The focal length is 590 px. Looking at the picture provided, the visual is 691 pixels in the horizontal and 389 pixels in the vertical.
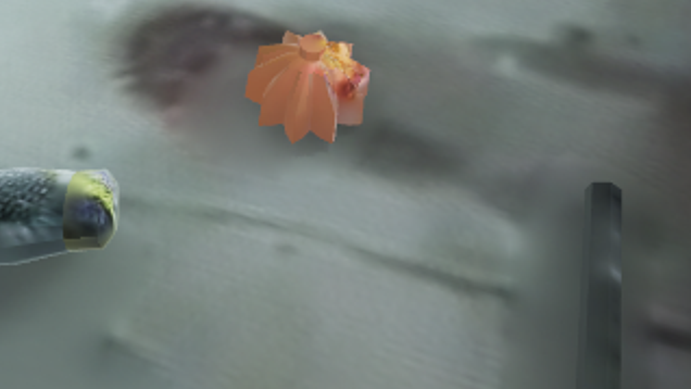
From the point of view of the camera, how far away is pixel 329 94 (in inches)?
5.28

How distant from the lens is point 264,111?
13.8 cm

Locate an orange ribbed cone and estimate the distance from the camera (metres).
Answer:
(320, 79), 0.134 metres

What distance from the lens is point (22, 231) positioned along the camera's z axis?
9.8 centimetres

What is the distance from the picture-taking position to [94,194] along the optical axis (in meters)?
0.11

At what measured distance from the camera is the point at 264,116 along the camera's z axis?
139mm

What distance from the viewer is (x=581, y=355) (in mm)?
123

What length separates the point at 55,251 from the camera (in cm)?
10.3

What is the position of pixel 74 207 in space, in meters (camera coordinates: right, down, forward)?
(-0.051, 0.003, 0.103)

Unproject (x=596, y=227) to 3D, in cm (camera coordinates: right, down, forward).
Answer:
(4.3, 0.4, 13.4)

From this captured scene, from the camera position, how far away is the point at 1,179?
105mm
